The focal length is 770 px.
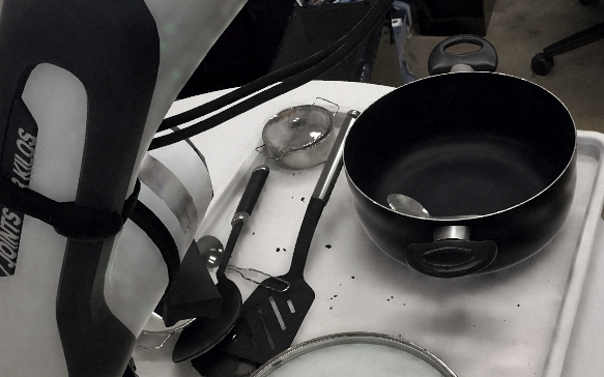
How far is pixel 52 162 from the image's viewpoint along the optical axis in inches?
12.00

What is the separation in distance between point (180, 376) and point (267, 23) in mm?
1197

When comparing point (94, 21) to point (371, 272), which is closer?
point (94, 21)

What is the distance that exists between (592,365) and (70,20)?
1.950 ft

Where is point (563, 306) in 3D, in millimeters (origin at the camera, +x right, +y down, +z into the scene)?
(247, 111, 725)

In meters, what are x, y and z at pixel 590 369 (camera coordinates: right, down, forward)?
(0.263, 0.165, 0.698)

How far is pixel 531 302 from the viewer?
0.760m

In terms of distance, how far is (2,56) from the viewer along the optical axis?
0.936 ft

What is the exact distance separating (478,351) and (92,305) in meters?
0.470

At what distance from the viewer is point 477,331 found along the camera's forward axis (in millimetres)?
751

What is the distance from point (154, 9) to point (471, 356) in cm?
55.0

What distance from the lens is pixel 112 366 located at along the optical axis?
38.9 cm

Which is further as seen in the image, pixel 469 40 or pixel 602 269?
pixel 469 40

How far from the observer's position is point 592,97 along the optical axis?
205.0 cm

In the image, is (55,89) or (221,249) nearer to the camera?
(55,89)

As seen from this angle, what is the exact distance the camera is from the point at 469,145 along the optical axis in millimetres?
943

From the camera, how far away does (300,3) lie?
2.196 metres
